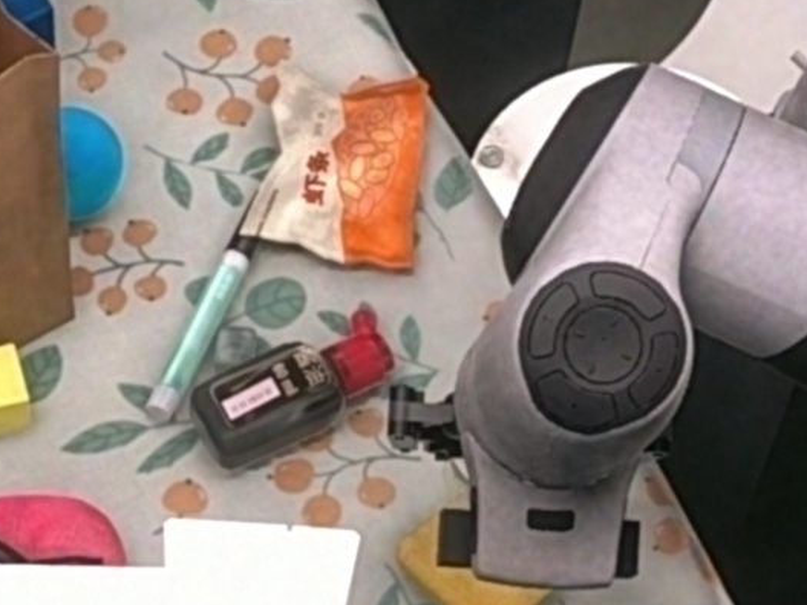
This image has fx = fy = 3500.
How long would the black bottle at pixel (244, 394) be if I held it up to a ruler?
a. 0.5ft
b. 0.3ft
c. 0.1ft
b
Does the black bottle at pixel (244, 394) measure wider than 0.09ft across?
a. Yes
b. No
a
